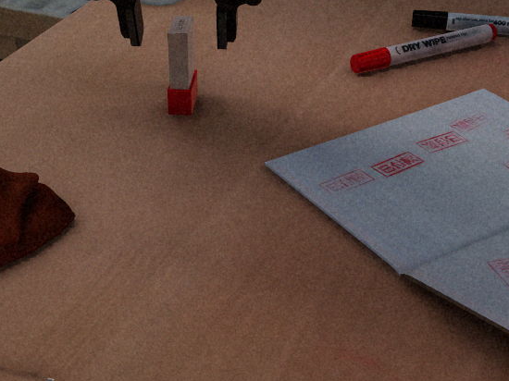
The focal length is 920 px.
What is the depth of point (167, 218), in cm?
60.0
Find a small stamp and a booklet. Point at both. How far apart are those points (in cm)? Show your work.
Small stamp: at (181, 51), depth ≈ 68.1 cm
Booklet: at (448, 195), depth ≈ 61.4 cm
Difference across the image ≈ 21.4 cm
Depth difference = 68.1 − 61.4 = 6.7 cm
Distance = √(difference across the image² + depth difference²) = √(21.4² + 6.7²) = 22.4 cm
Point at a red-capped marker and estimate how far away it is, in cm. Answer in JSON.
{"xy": [463, 40], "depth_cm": 79.8}
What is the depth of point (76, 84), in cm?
75.4
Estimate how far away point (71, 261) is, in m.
0.564
